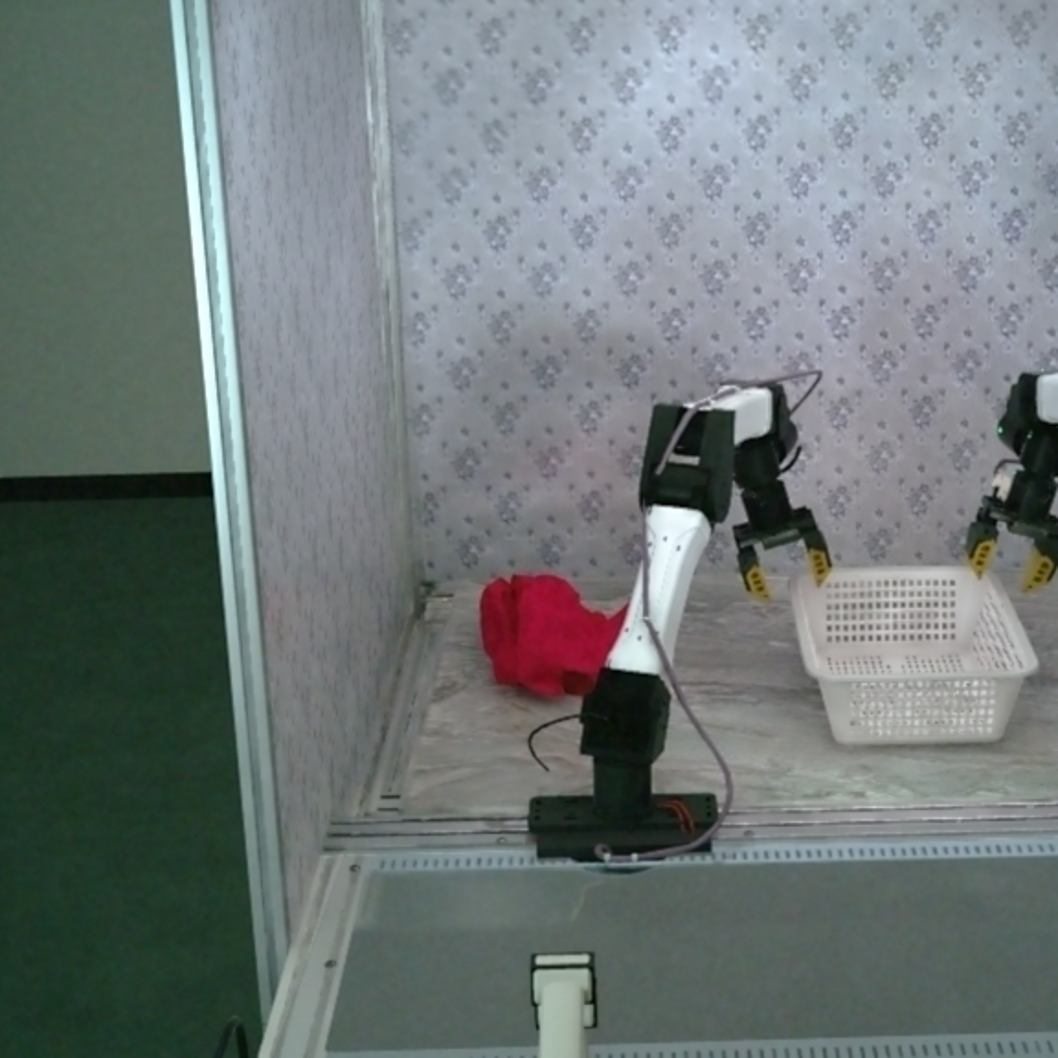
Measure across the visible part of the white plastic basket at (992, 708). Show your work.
Real size ≈ 26.6 cm
Edge pixels: (802, 658), (1033, 651)
Size in pixels = √((1033 - 802)² + (658 - 651)²) = 231 px
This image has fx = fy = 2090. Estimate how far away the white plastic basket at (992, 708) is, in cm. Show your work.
Depth = focal length × real size / size in pixels = 2090 × 26.6 / 231 = 240.7 cm
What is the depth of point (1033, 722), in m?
2.464
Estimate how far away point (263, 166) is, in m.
1.927
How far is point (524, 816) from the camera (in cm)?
225.2
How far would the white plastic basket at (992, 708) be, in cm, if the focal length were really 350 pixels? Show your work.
Depth = focal length × real size / size in pixels = 350 × 26.6 / 231 = 40.3 cm
